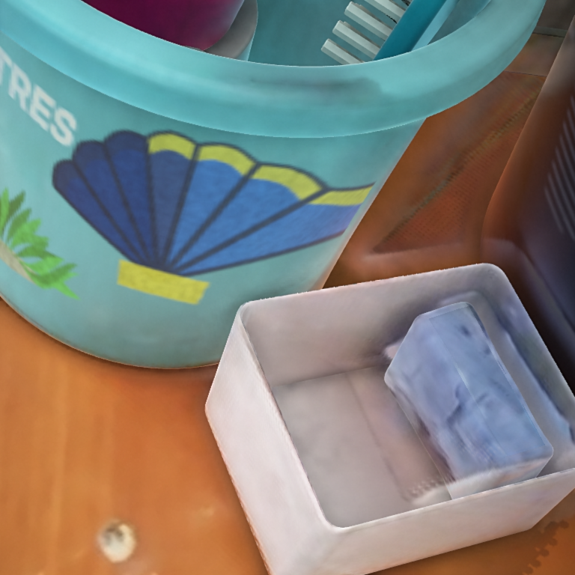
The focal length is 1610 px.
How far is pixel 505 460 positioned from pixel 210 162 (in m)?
0.150

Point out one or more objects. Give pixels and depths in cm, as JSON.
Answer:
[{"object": "blue soap bar", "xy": [488, 426], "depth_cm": 53.2}]

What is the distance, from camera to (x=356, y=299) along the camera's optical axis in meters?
0.550

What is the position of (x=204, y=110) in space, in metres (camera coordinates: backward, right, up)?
(-0.412, -0.021, 0.045)

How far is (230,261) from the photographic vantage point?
0.505 meters

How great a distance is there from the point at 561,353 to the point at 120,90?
0.226 metres

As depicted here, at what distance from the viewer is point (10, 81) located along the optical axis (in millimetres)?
462

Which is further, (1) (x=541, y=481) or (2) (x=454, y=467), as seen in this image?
(2) (x=454, y=467)

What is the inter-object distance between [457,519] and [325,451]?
0.061 metres

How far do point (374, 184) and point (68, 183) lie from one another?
0.321 feet

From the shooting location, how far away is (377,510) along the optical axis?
55.3cm

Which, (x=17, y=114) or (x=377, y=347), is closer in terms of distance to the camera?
(x=17, y=114)

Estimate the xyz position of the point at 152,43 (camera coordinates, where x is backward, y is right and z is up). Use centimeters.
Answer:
(-40.9, -3.4, 6.2)

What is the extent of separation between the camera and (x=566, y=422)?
1.785 ft

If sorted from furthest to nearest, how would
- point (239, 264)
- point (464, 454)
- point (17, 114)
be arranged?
point (464, 454)
point (239, 264)
point (17, 114)

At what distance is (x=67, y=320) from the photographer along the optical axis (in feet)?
1.793

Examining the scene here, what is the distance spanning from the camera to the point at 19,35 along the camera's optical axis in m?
0.415

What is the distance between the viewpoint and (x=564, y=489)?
1.758 ft
